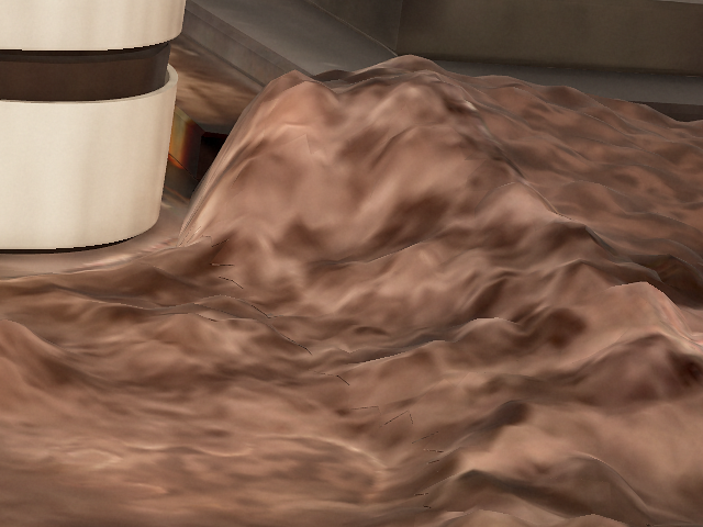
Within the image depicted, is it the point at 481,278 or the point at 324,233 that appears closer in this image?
the point at 481,278

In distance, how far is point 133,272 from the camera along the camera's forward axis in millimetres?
539

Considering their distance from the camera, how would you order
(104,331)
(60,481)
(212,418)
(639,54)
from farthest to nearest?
1. (639,54)
2. (104,331)
3. (212,418)
4. (60,481)

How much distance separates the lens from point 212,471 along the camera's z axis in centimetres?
44.7

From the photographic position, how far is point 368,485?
0.451 metres

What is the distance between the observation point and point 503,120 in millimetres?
578

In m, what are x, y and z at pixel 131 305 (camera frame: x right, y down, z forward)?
(-0.041, 0.008, 0.515)

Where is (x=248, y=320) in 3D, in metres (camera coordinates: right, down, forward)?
(-0.019, 0.010, 0.510)

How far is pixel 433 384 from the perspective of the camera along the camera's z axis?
0.480 m

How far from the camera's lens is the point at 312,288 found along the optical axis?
0.536 metres

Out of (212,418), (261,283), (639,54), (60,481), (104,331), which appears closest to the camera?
(60,481)

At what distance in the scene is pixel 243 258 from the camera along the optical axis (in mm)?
547

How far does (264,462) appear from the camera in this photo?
45.5cm

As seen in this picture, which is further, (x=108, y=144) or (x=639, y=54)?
(x=639, y=54)

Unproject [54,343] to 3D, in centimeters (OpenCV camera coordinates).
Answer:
(-5.3, 1.4, 49.8)

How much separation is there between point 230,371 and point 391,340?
0.036 metres

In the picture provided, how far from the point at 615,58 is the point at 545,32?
0.021 metres

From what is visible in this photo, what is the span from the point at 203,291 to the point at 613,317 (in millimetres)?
87

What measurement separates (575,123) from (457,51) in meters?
0.094

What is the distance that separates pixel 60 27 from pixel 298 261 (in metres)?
0.066

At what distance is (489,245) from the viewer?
0.530m

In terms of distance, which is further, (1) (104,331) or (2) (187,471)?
(1) (104,331)

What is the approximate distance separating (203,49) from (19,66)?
18.9cm
